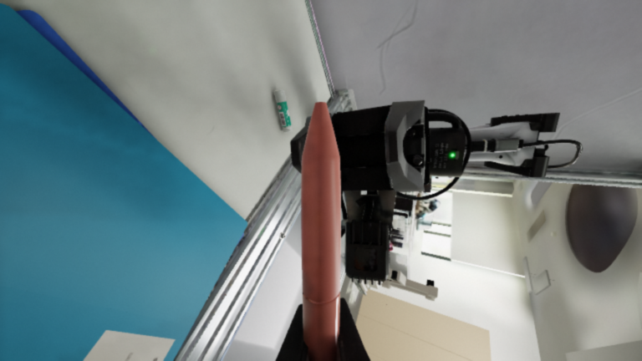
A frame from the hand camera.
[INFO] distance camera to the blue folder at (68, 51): 6.9 inches
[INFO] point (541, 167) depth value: 11.7 inches
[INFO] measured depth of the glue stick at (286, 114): 16.2 inches
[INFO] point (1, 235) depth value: 5.6 inches
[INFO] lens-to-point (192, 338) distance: 11.4 inches
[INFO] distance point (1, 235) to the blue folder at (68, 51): 6.0 inches
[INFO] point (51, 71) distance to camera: 6.4 inches
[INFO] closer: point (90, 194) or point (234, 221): Point (90, 194)
